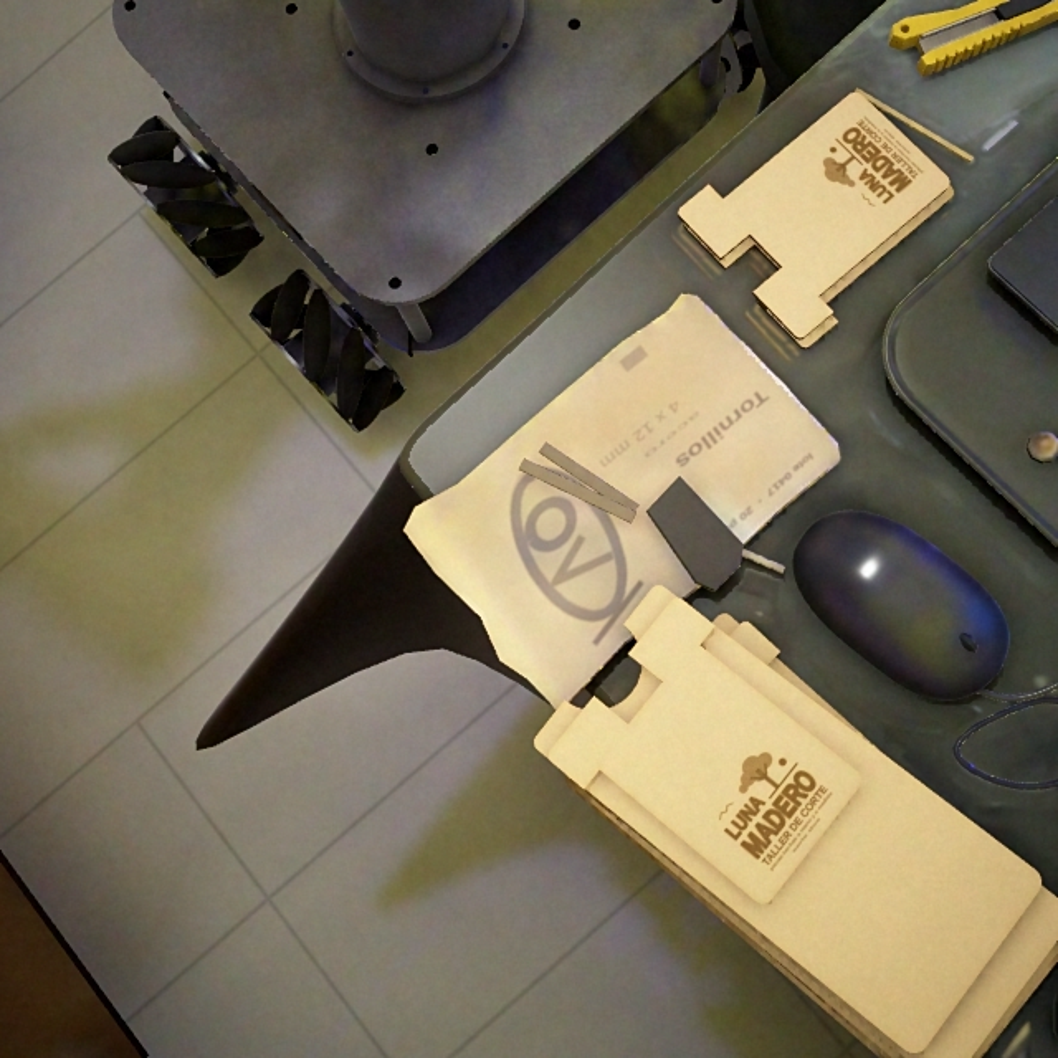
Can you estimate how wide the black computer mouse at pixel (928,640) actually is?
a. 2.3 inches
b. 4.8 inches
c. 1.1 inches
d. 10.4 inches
a. 2.3 inches

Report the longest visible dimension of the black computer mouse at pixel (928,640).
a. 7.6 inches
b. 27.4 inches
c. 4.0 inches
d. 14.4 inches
c. 4.0 inches

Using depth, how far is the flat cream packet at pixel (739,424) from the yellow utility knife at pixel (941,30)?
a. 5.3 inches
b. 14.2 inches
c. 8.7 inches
c. 8.7 inches

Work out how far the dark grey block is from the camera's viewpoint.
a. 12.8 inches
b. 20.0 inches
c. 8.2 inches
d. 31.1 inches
b. 20.0 inches

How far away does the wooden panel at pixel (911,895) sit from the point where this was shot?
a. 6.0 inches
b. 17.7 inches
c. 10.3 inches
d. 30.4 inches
b. 17.7 inches

